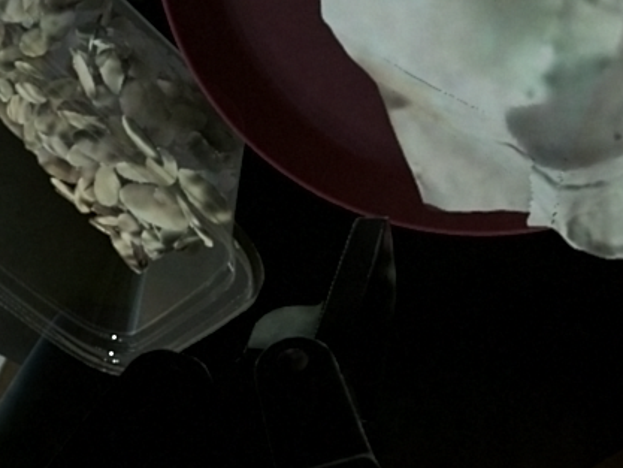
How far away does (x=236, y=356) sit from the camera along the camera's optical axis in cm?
33.4

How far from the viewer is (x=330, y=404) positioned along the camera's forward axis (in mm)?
71

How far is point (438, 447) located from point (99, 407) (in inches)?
13.96

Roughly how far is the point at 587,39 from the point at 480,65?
2.9cm

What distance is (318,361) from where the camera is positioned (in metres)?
0.078

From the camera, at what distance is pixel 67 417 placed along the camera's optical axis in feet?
0.870

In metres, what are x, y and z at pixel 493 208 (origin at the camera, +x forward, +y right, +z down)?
(0.184, 0.062, -0.008)

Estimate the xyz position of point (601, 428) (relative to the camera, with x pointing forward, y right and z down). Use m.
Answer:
(0.334, 0.187, 0.141)

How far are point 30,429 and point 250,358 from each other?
9.28 inches

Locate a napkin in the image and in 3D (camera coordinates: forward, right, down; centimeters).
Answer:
(553, 38), at (11.3, 5.4, -4.4)

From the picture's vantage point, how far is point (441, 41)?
0.132m

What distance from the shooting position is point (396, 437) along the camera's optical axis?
379 millimetres

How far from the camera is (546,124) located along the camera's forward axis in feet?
0.415

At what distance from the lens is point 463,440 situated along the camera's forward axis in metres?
0.368
